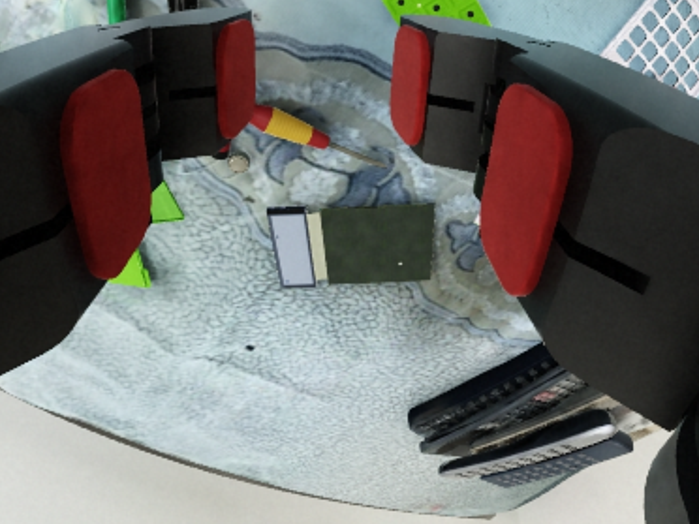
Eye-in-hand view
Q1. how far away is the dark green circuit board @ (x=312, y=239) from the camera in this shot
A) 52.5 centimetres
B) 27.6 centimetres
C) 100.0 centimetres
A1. B

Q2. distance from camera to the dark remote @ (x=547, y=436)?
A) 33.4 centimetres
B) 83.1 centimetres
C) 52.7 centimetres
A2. A

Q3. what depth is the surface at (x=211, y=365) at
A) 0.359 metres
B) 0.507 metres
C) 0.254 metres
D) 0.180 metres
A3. A

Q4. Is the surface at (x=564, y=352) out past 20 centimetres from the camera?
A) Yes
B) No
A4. B

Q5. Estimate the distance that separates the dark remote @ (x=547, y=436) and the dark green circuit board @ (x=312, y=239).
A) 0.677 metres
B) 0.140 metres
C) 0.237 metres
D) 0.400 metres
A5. C

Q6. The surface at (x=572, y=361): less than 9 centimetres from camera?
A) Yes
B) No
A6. A

